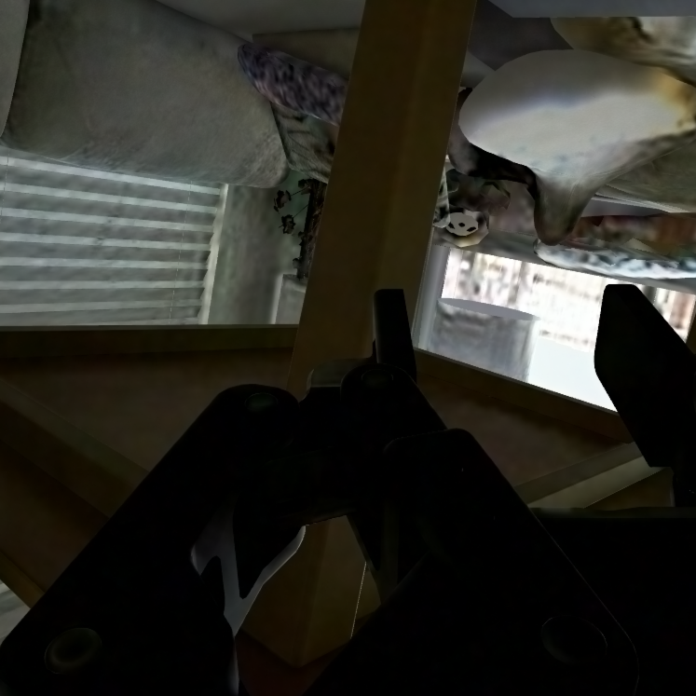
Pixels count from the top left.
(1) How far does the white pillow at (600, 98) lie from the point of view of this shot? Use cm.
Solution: 138.3 cm.
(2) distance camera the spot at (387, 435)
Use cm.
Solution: Its depth is about 10.7 cm.
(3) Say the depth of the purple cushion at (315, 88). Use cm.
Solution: The depth is 151.1 cm.
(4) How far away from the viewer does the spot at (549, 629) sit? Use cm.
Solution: 7.2 cm, roughly.
